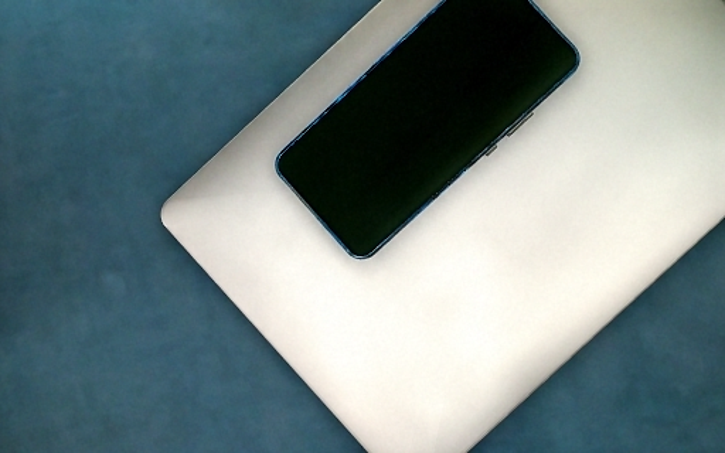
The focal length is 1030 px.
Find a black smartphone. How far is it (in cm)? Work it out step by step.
Pixel: (415, 94)
Opposite edges: (315, 218), (539, 8)
Apparent span = sqrt((539 - 315)^2 + (218 - 8)^2) = 307 px
Physical span ≈ 16.2 cm
Depth = focal length * physical span / apparent span = 1030 * 16.2 / 307 = 54.4 cm
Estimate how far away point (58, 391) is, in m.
0.581
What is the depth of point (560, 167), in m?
0.547
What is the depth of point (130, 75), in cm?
57.8
